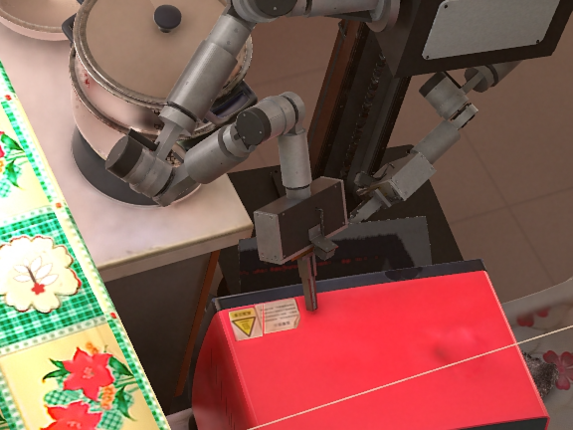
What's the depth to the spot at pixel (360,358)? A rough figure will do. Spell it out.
Two hundred ninety centimetres.

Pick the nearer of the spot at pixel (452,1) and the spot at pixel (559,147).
The spot at pixel (452,1).

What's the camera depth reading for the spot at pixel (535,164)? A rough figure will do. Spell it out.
Four hundred fifty-six centimetres.

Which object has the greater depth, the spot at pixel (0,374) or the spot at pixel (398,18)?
The spot at pixel (398,18).

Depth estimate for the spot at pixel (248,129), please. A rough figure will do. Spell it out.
Two hundred seventy-six centimetres.

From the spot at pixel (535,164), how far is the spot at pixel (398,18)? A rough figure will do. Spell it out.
One hundred fifty-seven centimetres.

